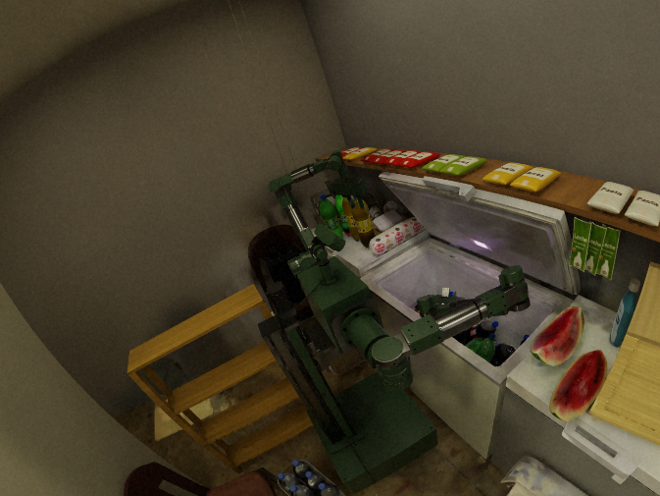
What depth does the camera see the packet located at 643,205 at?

about 53 cm

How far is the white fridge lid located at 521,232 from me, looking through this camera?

about 94 cm

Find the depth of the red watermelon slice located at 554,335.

about 80 cm

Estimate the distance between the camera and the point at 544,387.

about 74 cm

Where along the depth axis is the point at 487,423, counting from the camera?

about 105 cm

